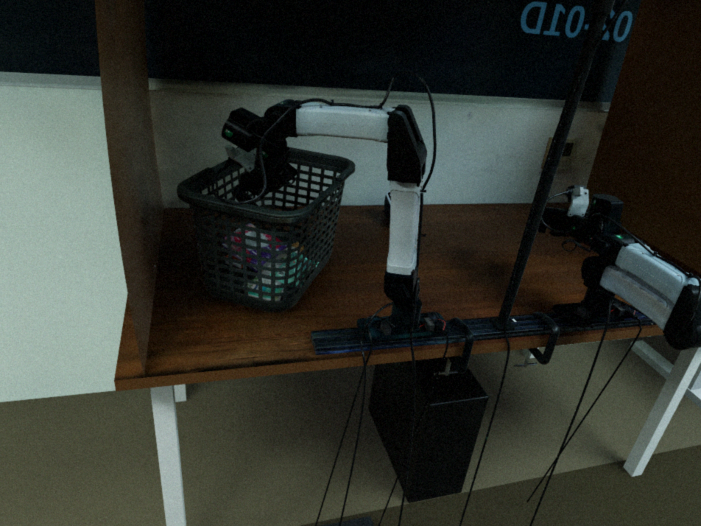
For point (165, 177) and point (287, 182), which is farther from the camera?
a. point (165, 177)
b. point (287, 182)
a.
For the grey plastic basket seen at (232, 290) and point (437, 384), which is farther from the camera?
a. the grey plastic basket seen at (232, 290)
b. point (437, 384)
b.
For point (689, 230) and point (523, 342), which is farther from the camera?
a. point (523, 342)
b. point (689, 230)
b.
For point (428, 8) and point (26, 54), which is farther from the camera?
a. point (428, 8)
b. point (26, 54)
a.
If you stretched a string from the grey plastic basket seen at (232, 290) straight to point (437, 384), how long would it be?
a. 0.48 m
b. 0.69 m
b.
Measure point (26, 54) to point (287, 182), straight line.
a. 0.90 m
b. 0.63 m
a.
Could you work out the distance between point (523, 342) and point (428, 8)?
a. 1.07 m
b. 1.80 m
a.
